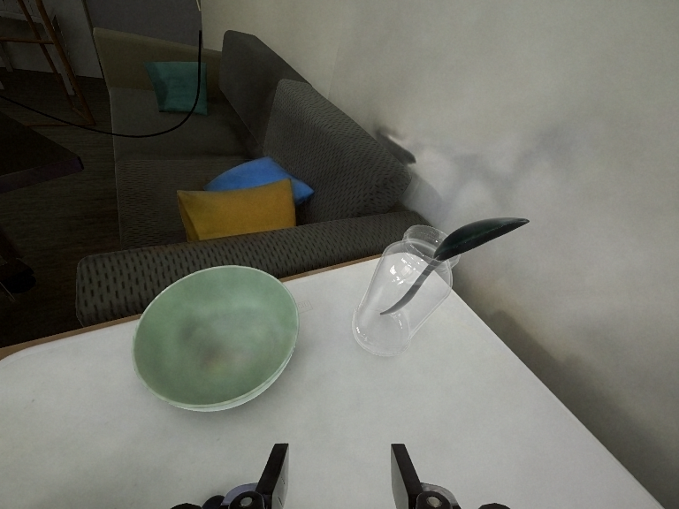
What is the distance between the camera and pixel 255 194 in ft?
2.330

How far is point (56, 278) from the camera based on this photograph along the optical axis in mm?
1042

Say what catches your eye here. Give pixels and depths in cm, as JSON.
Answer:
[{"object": "black spoon", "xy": [479, 231], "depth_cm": 20.9}, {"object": "clear glass jar", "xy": [390, 292], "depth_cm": 29.2}, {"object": "green bowl", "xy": [224, 330], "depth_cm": 33.6}]

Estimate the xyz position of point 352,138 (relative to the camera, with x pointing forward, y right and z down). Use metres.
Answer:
(0.792, 0.037, -0.333)

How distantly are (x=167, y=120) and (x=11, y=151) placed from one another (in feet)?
3.174

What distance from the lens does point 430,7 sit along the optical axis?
2.185 ft

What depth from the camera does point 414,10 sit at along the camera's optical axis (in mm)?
703

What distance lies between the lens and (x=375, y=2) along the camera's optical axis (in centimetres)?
80.3

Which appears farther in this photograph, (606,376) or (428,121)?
(428,121)

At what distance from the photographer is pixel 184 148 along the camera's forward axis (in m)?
1.078

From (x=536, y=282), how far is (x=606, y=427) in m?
0.291

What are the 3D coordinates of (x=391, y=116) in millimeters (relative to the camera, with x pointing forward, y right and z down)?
(832, 155, -416)

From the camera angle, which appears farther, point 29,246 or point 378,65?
point 29,246

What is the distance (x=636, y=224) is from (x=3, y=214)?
2.064 m

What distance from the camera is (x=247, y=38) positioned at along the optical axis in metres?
1.352

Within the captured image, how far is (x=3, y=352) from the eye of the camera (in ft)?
0.999

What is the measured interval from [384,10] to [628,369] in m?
1.013

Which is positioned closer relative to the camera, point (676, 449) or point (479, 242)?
point (479, 242)
